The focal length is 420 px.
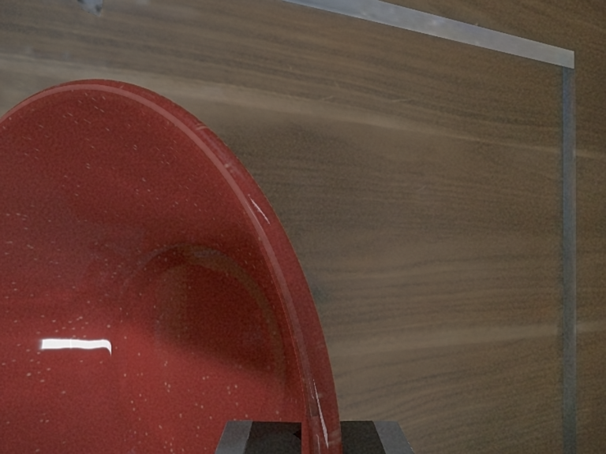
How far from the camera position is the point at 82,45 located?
0.810 ft

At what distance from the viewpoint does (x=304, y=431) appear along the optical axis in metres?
0.11

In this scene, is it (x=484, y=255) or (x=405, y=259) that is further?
(x=484, y=255)

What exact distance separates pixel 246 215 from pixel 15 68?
9.22 inches

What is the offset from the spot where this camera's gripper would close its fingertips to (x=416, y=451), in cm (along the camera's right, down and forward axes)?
(8.8, 13.2, 24.8)

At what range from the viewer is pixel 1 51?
231 millimetres

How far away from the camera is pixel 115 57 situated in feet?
0.83

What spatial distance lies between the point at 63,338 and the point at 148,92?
121 millimetres

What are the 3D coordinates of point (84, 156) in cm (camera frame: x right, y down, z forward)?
(-6.8, -2.2, 13.1)

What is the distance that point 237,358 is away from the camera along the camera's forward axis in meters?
0.14

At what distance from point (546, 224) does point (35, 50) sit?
0.42 meters

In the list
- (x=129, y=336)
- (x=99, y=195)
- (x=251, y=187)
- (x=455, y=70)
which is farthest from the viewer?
(x=455, y=70)

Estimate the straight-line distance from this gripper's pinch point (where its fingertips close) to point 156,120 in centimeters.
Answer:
7.8

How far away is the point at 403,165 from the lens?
334 millimetres

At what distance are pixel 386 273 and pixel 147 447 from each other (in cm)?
21.4

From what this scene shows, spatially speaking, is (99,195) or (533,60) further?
(533,60)

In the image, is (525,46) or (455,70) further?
(525,46)

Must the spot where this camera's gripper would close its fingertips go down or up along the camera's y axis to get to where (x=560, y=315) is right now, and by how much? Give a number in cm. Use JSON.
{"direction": "down", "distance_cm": 3.8}

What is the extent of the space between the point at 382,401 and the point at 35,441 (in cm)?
23.8

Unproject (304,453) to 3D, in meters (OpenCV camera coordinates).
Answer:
(0.000, 0.057, 0.106)

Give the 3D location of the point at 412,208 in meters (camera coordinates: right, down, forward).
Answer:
(0.088, -0.015, 0.337)

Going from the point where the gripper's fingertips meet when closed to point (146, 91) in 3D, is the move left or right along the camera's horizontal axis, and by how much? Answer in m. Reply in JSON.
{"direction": "left", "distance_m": 0.036}

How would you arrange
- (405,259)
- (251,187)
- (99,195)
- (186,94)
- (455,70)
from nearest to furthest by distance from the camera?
(251,187) → (99,195) → (186,94) → (405,259) → (455,70)

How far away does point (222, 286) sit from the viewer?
0.474 feet

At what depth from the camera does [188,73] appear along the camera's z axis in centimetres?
27.0

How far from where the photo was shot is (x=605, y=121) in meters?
0.43

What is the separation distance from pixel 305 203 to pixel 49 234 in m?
0.18
